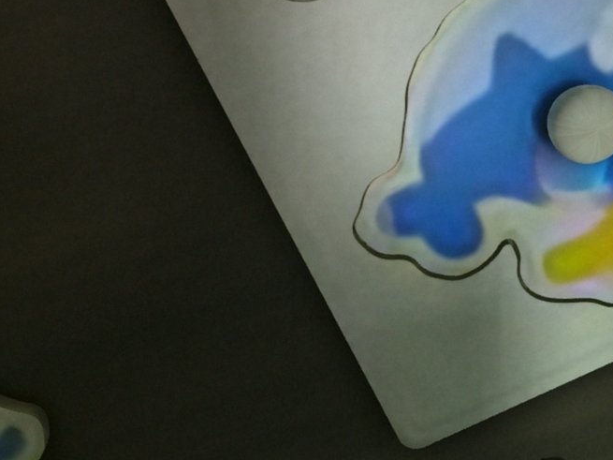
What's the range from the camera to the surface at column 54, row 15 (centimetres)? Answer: 12.6 cm
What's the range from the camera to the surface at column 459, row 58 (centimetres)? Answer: 12.9 cm
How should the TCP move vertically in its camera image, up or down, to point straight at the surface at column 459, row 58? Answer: Up
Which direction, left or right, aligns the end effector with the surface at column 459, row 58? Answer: Right
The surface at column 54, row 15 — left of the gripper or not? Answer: Yes
